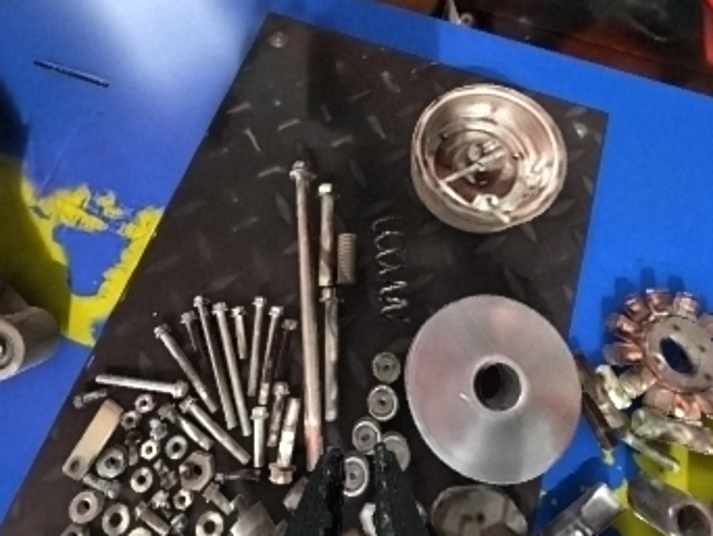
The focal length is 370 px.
How much jaw opening does the silver pulley cone require? Tell me briefly.
From the image, the width of the silver pulley cone is estimated at 11.1 centimeters.

